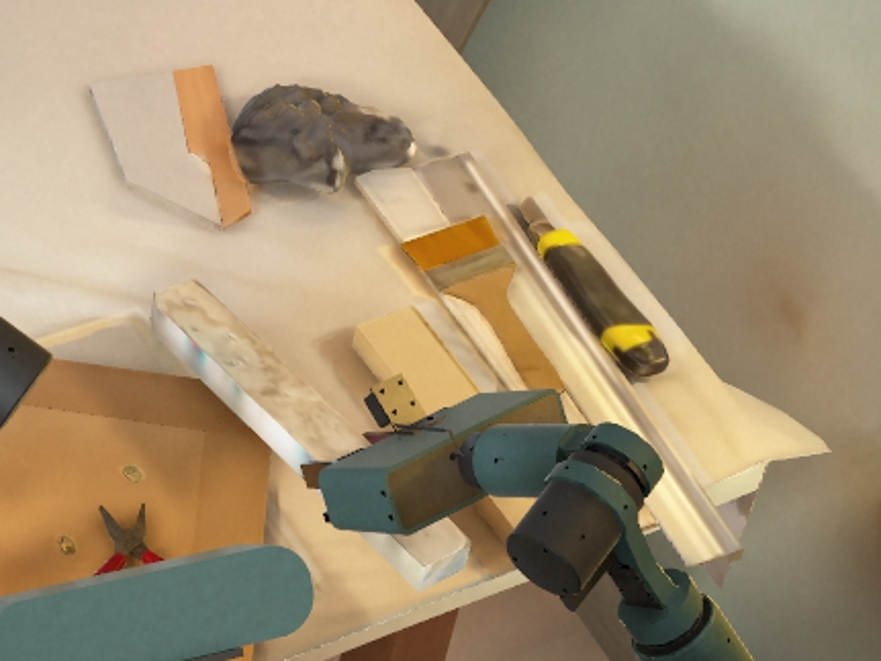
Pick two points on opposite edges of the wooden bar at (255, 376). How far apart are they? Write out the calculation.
Physical span ≈ 5.0 cm
Edge pixels: (228, 405), (277, 354)
Span in the image = √((277 − 228)² + (405 − 354)²) = 71 px
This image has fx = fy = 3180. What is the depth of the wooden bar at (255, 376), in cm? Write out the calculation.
Depth = focal length × physical span ÷ span in the image = 3180 × 5.0 ÷ 71 = 223.9 cm
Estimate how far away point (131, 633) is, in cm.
142.8
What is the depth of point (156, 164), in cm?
239.3
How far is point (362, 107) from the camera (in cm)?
244.4
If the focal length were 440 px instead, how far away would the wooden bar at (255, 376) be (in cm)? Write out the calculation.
Depth = focal length × physical span ÷ span in the image = 440 × 5.0 ÷ 71 = 31.0 cm
